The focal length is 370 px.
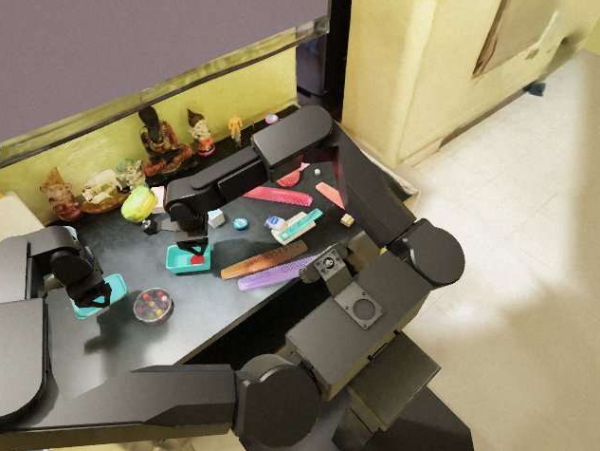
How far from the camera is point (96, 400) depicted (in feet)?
1.595

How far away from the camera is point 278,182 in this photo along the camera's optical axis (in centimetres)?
111.2

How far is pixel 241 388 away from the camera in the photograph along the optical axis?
1.799ft

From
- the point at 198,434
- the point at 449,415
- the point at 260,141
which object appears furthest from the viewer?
the point at 449,415

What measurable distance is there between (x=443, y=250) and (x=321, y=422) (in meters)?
0.835

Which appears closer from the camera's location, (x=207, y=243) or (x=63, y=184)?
(x=207, y=243)

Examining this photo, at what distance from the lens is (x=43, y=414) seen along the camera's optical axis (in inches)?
17.92

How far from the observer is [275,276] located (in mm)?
926

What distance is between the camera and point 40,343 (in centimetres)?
49.4

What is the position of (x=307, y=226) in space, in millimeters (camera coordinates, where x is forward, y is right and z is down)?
(1024, 21, 2)

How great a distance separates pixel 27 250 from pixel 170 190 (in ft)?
0.859

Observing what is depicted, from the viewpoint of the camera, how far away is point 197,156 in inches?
46.75

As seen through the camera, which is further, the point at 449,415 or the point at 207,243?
the point at 449,415

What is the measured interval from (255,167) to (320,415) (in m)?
0.933

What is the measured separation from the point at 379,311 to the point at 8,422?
529 mm

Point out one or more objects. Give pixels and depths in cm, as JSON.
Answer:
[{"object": "elephant god figurine", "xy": [203, 134], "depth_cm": 113.7}, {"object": "white cow figurine", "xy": [98, 194], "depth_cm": 104.4}, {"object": "purple comb", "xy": [285, 276], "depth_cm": 92.5}, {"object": "reddish brown figurine", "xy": [52, 179], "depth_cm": 94.8}, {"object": "dark seated figurine", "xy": [164, 139], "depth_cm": 107.7}, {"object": "teal comb", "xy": [314, 214], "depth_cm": 104.8}]

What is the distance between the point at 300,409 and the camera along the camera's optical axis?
1.876 feet

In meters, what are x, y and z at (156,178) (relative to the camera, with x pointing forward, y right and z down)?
(1.126, -0.437, -0.145)
